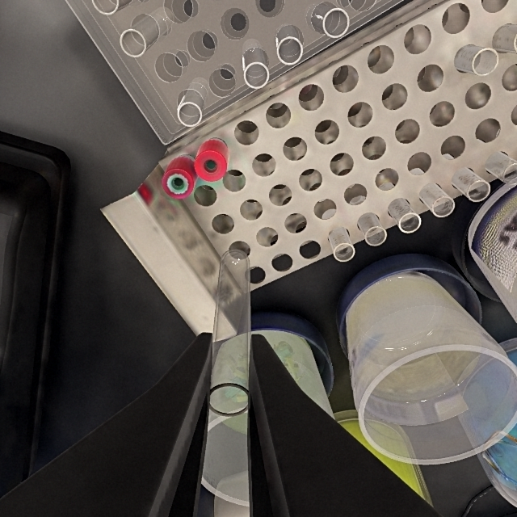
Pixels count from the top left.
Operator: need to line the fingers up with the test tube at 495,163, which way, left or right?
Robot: Going by the photo, right.
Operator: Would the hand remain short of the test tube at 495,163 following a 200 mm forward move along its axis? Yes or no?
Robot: no
